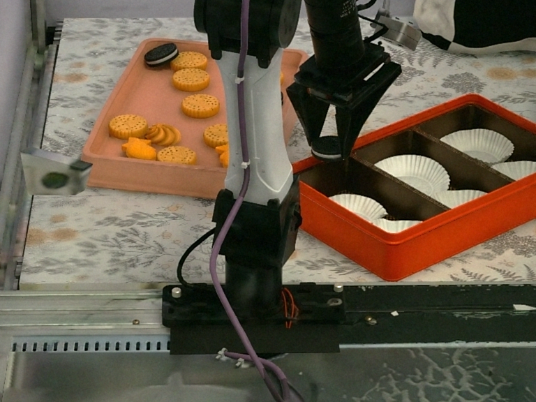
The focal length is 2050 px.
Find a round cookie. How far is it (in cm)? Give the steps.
Location: (208, 109)
Opposite edges: (181, 106), (219, 106)
Apparent size = 219 - 181 = 38 px
True size ≈ 4.9 cm
Depth = focal length × true size / apparent size = 2050 × 4.9 / 38 = 264.3 cm
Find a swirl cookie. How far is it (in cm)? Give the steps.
Location: (158, 138)
Opposite edges: (147, 135), (180, 135)
Apparent size = 180 - 147 = 33 px
True size ≈ 4.2 cm
Depth = focal length × true size / apparent size = 2050 × 4.2 / 33 = 260.9 cm
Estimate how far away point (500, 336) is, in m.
2.198
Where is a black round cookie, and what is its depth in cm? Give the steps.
Location: (160, 54)
Opposite edges: (146, 61), (177, 48)
Apparent size = √((177 - 146)² + (61 - 48)²) = 34 px
True size ≈ 4.5 cm
Depth = focal length × true size / apparent size = 2050 × 4.5 / 34 = 271.3 cm
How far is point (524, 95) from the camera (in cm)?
270.0
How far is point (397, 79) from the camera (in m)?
2.740
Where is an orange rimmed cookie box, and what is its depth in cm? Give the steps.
Location: (497, 216)
Opposite edges: (307, 232), (521, 225)
Apparent size = √((521 - 307)² + (232 - 225)²) = 214 px
True size ≈ 25.3 cm
Depth = focal length × true size / apparent size = 2050 × 25.3 / 214 = 242.4 cm
